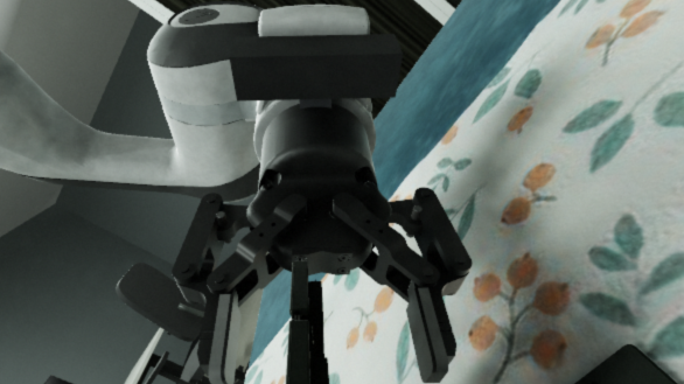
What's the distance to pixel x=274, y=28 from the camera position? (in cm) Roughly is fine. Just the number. 21
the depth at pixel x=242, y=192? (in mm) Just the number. 359
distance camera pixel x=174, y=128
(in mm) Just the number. 317
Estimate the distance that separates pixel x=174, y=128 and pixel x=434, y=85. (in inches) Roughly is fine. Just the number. 15
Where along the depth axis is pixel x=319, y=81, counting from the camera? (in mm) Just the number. 205
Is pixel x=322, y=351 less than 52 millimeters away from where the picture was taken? No.
